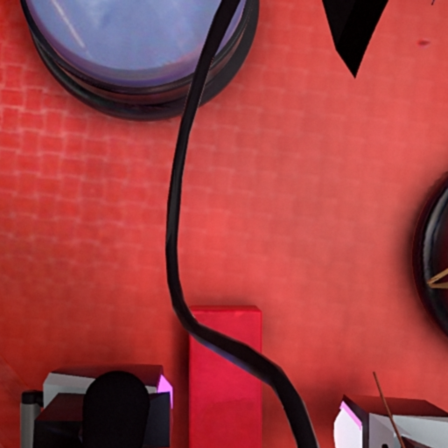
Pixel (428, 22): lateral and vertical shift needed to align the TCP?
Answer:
right 6.7 centimetres, up 13.3 centimetres
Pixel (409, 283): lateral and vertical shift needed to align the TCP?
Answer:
right 6.1 centimetres, up 3.7 centimetres
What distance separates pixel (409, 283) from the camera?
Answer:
around 18.9 centimetres
